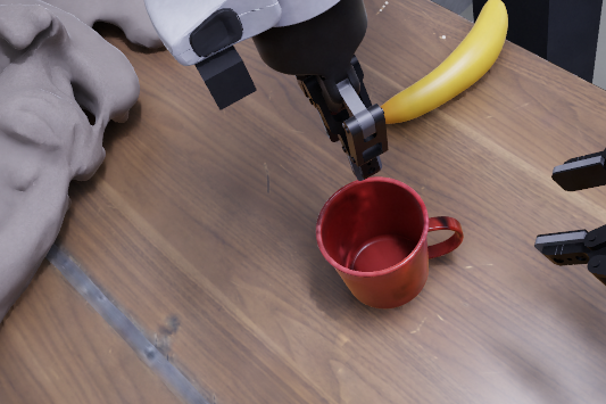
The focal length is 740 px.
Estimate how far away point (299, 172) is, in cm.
74.9
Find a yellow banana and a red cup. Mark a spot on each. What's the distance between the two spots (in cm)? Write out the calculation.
Yellow banana: at (412, 104), depth ≈ 72.3 cm
Red cup: at (393, 255), depth ≈ 67.5 cm
Difference across the image ≈ 14.7 cm
Depth difference = 72.3 - 67.5 = 4.8 cm
Total distance = √(difference across the image² + depth difference²) = √(14.7² + 4.8²) = 15.5 cm
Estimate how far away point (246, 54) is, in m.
0.848
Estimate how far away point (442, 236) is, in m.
0.676
